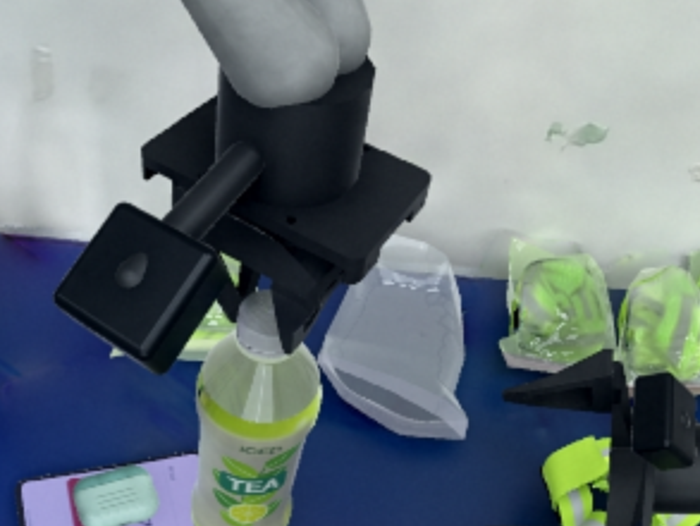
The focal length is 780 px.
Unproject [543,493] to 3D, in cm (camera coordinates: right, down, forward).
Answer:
(16.5, 19.1, 62.4)

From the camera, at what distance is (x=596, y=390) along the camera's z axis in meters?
0.49

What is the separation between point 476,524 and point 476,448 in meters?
0.07

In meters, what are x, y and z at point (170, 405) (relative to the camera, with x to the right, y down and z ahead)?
(-0.147, 0.119, 0.629)

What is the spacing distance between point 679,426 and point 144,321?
281mm

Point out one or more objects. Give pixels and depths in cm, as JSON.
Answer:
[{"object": "packed clear zip bag", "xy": [576, 321], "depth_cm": 69.5}, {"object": "empty clear zip bag", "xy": [366, 355], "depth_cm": 66.5}]

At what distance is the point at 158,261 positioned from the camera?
9.30 inches

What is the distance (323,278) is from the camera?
289 mm

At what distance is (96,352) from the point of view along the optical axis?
2.142 feet

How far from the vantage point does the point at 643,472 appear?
42.9cm

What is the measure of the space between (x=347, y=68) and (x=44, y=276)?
1.733ft

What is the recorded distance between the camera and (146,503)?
53.3 centimetres

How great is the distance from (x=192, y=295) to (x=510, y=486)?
46.6 cm

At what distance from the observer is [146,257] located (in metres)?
0.24

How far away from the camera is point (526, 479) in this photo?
0.63 metres
